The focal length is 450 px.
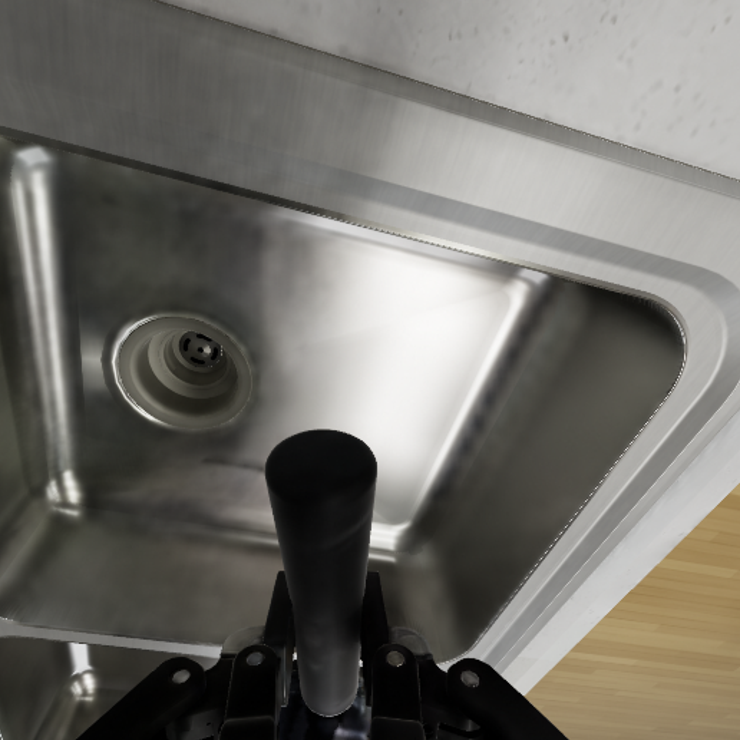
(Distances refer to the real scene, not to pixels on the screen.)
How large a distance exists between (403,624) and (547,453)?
8.78 inches

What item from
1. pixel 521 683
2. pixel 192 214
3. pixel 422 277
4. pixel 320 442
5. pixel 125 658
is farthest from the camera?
pixel 125 658

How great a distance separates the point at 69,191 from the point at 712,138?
1.133 feet

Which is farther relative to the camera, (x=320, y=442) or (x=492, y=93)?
(x=492, y=93)

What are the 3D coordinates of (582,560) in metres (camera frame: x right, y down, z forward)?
(0.147, 0.133, 0.318)

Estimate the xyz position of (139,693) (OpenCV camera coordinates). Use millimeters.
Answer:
(-56, 79, 102)

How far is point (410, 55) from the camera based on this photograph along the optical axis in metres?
0.17

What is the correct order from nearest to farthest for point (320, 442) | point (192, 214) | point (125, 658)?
point (320, 442)
point (192, 214)
point (125, 658)

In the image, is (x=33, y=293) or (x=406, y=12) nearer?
(x=406, y=12)

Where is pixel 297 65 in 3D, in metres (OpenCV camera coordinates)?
(-0.026, -0.107, 0.160)

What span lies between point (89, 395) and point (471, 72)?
361 millimetres

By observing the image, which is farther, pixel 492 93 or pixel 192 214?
pixel 192 214

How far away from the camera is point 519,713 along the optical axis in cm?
10.4

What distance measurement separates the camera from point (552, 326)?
1.144ft

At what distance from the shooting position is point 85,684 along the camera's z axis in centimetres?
57.8

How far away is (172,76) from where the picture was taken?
0.514ft

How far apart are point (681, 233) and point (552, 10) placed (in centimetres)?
10.3

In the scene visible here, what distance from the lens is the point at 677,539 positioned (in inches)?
12.55

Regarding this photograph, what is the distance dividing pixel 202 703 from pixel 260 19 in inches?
8.25

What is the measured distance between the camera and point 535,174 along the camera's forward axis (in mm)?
185

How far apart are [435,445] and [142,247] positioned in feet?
0.96

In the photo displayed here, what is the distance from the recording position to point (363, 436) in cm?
41.1

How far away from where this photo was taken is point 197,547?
420mm
